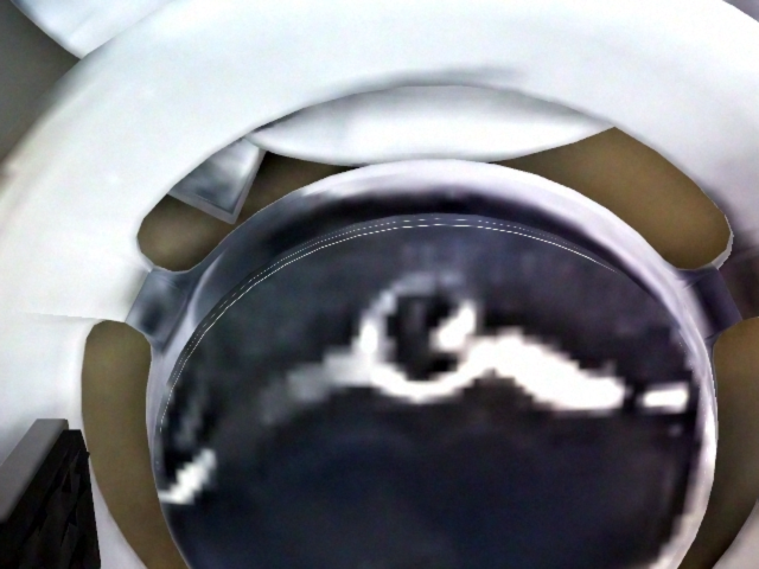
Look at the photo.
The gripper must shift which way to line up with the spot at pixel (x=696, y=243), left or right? right
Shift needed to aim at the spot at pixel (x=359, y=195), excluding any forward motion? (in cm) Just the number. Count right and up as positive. (-1, 4)
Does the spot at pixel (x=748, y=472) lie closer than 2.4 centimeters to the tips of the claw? No.
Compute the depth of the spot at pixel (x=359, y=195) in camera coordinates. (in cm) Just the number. 11
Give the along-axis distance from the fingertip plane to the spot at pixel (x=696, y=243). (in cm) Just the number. 3
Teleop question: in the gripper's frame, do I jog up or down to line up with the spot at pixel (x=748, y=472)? down
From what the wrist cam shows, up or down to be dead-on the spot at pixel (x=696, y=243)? up
